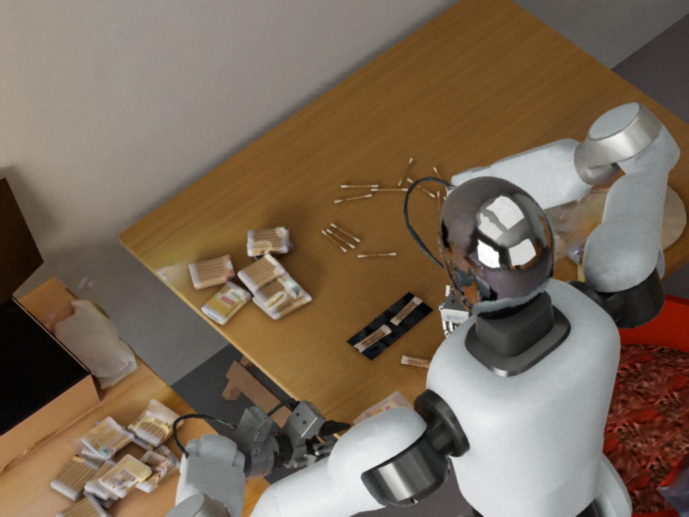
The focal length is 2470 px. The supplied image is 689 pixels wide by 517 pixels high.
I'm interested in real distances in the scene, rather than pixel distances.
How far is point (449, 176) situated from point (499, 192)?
1.232 m

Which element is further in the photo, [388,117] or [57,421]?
[388,117]

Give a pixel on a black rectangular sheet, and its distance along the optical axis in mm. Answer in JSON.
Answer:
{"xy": [418, 314], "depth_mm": 4253}

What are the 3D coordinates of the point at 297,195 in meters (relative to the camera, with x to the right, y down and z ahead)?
(-0.086, -0.114, 4.465)

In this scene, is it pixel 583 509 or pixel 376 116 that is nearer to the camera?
pixel 583 509

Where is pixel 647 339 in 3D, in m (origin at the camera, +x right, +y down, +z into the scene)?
(0.579, 0.155, 4.716)

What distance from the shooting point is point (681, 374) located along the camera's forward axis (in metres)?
4.643

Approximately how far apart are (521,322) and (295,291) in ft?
3.253

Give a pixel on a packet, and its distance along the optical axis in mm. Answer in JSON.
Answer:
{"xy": [216, 312], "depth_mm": 4289}

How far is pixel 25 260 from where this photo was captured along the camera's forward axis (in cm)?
426.8

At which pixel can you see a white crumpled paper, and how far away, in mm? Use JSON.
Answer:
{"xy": [92, 331], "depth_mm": 4306}

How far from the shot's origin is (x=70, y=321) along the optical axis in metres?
4.321

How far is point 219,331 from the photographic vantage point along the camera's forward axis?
4.295m

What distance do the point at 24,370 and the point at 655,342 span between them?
1.260 metres

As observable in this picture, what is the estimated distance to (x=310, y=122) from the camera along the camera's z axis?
180.25 inches

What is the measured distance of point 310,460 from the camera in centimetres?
400.3

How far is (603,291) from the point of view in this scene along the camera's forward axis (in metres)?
3.509

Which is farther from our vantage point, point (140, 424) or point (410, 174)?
point (410, 174)

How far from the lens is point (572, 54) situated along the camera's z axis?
4612 millimetres

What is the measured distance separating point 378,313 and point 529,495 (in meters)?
0.814
